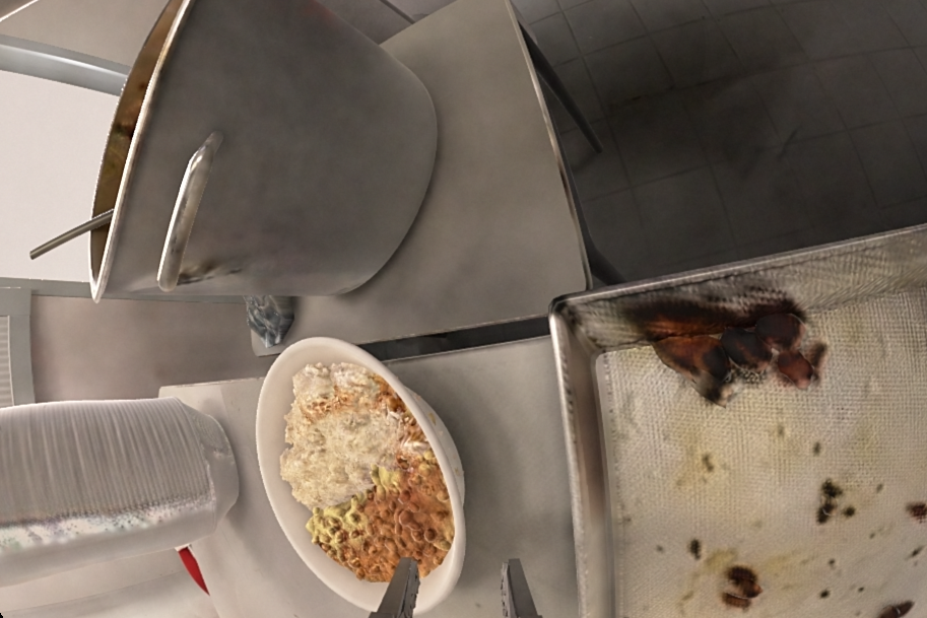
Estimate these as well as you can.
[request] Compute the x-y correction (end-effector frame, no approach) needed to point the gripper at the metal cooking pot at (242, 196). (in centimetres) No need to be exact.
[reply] left 16 centimetres, then up 19 centimetres
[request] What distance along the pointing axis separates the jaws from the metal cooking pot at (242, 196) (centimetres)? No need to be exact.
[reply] 10 centimetres
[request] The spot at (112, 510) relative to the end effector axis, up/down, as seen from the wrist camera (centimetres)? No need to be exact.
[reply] down 8 centimetres
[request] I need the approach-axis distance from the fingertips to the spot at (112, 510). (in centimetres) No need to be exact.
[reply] 8 centimetres
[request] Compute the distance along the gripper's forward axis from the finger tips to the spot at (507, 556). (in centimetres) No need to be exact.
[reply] 7 centimetres
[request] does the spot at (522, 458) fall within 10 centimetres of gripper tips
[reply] yep
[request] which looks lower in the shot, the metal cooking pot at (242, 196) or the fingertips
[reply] the fingertips
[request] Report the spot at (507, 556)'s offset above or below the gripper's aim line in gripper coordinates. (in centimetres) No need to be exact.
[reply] down 4 centimetres
